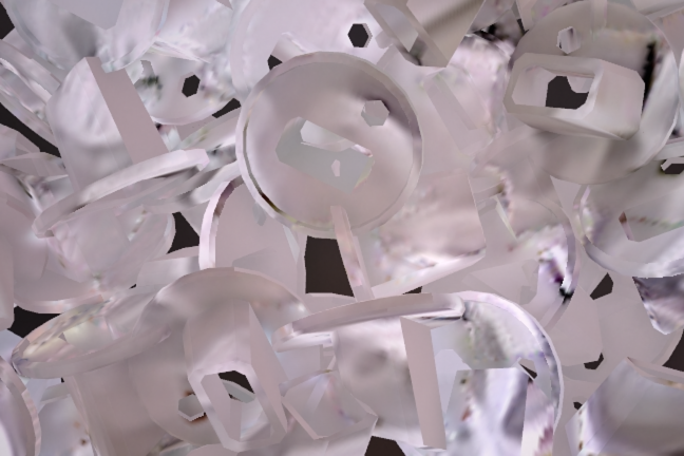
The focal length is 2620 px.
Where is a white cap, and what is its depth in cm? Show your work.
Pixel: (278, 121)
Opposite edges: (262, 78), (396, 212)
Apparent size = sqrt((396 - 262)^2 + (212 - 78)^2) = 190 px
Real size: about 3.3 cm
Depth = focal length * real size / apparent size = 2620 * 3.3 / 190 = 45.5 cm
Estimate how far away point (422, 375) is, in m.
0.443
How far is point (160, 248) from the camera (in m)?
0.476
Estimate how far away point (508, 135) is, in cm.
47.3
